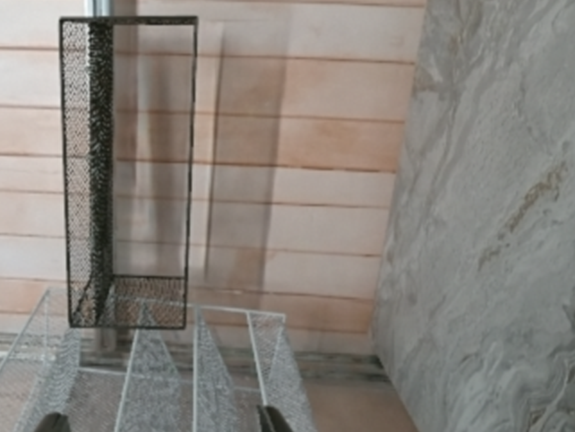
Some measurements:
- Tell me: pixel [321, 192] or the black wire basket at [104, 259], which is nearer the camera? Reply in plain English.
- The black wire basket at [104, 259] is closest.
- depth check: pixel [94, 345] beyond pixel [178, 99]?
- yes
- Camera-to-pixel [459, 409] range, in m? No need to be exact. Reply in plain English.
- Roughly 0.48 meters.
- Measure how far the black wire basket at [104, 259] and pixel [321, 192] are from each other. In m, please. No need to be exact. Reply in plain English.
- I'd say 0.29 meters.
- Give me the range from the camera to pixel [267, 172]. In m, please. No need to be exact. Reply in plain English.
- About 0.59 meters from the camera.
